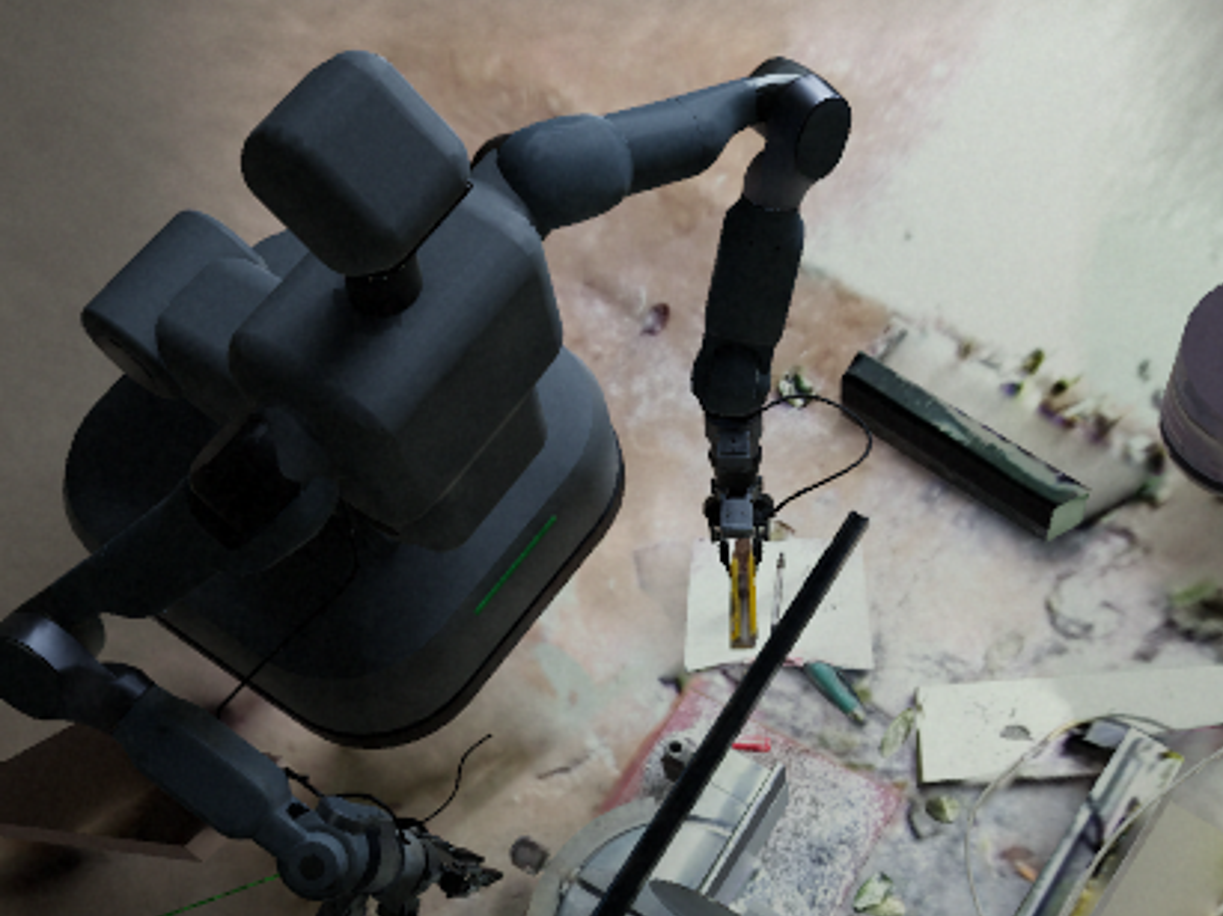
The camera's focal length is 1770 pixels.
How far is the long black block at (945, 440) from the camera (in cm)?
240.8
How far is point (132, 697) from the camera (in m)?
1.820
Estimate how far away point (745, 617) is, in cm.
235.2
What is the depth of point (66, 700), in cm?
178.8
